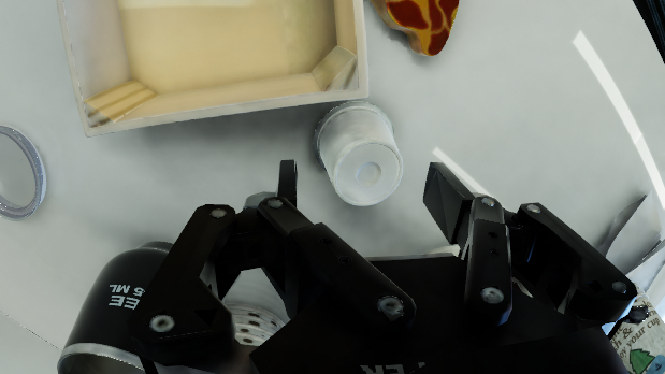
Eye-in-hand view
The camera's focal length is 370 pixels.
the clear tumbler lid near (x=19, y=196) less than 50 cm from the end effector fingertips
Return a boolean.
true
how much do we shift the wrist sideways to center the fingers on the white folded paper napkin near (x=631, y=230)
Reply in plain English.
The arm's lateral step to align the jaws with the white folded paper napkin near (x=631, y=230) is 29.0 cm right.
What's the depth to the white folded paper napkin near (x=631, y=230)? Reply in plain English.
The white folded paper napkin near (x=631, y=230) lies at roughly 23.7 cm from the camera.
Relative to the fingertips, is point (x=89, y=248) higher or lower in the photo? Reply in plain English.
Point (x=89, y=248) is lower in the photo.
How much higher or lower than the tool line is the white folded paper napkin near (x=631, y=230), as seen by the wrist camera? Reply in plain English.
In the wrist view, the vertical jog that puts the tool tip in line with the white folded paper napkin near (x=631, y=230) is 7.5 cm down.
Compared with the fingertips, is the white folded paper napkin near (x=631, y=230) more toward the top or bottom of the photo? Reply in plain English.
The white folded paper napkin near (x=631, y=230) is nearer the bottom of the photo than the fingertips.
